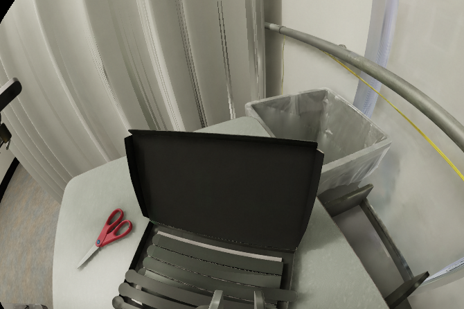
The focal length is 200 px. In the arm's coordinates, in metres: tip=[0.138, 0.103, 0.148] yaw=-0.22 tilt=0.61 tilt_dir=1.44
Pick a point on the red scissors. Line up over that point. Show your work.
Red scissors: at (106, 237)
Spot straight below the gripper: (245, 302)
Offset right in the image ≈ -0.276 m
Offset up in the image ≈ 0.084 m
Image right, in the arm's axes = (cos(yaw), sin(yaw)) = (cos(-0.22), sin(-0.22)) = (0.976, -0.218)
Image up, in the arm's axes = (-sin(yaw), cos(yaw)) = (0.218, 0.976)
Move = offset right × image right + offset up × image up = -0.276 × (0.976, -0.218) + 0.084 × (0.218, 0.976) = (-0.251, 0.142) m
Goal = tip + move = (0.138, 0.103) + (-0.251, 0.142) = (-0.113, 0.245) m
Distance to move = √((-0.251)² + 0.142²) = 0.288 m
Already lined up (within 0.02 m)? 0.288 ≥ 0.02, so no
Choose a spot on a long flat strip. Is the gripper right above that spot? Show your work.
Long flat strip: at (247, 255)
Spot straight below the gripper: (245, 302)
Offset right in the image ≈ 0.002 m
Offset up in the image ≈ 0.075 m
Image right, in the arm's axes = (cos(yaw), sin(yaw)) = (cos(-0.22), sin(-0.22)) = (0.976, -0.218)
Image up, in the arm's axes = (-sin(yaw), cos(yaw)) = (0.218, 0.976)
Move = offset right × image right + offset up × image up = 0.002 × (0.976, -0.218) + 0.075 × (0.218, 0.976) = (0.018, 0.073) m
Goal = tip + move = (0.138, 0.103) + (0.018, 0.073) = (0.156, 0.176) m
Distance to move = √(0.018² + 0.073²) = 0.075 m
Lined up (within 0.02 m)? 0.075 ≥ 0.02, so no
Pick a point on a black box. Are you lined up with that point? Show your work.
Black box: at (217, 166)
Spot straight below the gripper: (245, 302)
Offset right in the image ≈ -0.028 m
Offset up in the image ≈ 0.153 m
Image right, in the arm's axes = (cos(yaw), sin(yaw)) = (cos(-0.22), sin(-0.22)) = (0.976, -0.218)
Image up, in the arm's axes = (-sin(yaw), cos(yaw)) = (0.218, 0.976)
Move = offset right × image right + offset up × image up = -0.028 × (0.976, -0.218) + 0.153 × (0.218, 0.976) = (0.006, 0.155) m
Goal = tip + move = (0.138, 0.103) + (0.006, 0.155) = (0.144, 0.258) m
Distance to move = √(0.006² + 0.155²) = 0.155 m
Lined up (within 0.02 m)? 0.155 ≥ 0.02, so no
